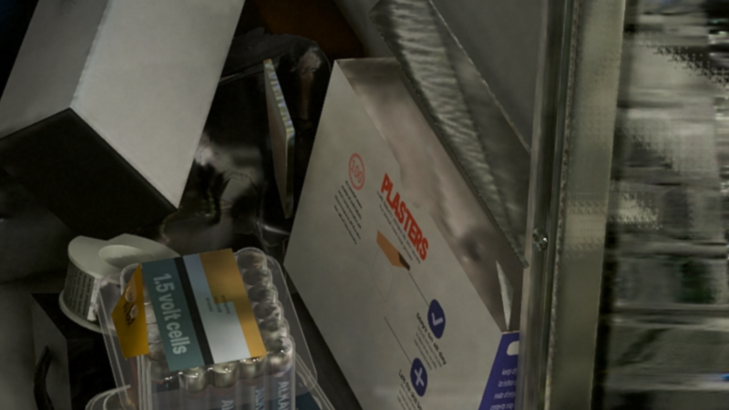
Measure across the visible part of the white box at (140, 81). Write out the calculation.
Physical span: about 7.7 cm
Edges: (22, 43), (211, 104)
Apparent span = sqrt((211 - 22)^2 + (104 - 43)^2) = 199 px
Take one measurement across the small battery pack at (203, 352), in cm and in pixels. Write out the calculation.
Physical span: about 7.1 cm
Edges: (113, 376), (300, 327)
Apparent span = sqrt((300 - 113)^2 + (376 - 327)^2) = 193 px
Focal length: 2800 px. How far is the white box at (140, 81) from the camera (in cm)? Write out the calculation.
Distance = focal length * physical span / apparent span = 2800 * 7.7 / 199 = 108.3 cm
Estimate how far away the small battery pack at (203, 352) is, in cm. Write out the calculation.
Distance = focal length * physical span / apparent span = 2800 * 7.1 / 193 = 103.0 cm
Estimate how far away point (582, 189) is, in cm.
84.7
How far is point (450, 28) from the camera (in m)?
1.02
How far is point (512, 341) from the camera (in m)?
0.94
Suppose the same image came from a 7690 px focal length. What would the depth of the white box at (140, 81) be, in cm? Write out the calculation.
Distance = focal length * physical span / apparent span = 7690 * 7.7 / 199 = 297.6 cm
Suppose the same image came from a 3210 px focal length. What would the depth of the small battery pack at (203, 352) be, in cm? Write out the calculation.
Distance = focal length * physical span / apparent span = 3210 * 7.1 / 193 = 118.1 cm
